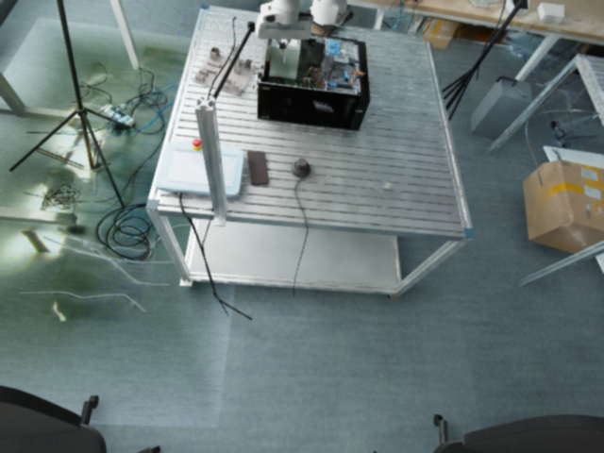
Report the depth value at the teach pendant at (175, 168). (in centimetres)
around 125 centimeters
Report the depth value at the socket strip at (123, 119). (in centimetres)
around 241 centimeters
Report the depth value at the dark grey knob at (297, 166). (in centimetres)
around 134 centimeters
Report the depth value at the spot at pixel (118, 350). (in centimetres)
around 178 centimeters
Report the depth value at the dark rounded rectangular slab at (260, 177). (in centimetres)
around 132 centimeters
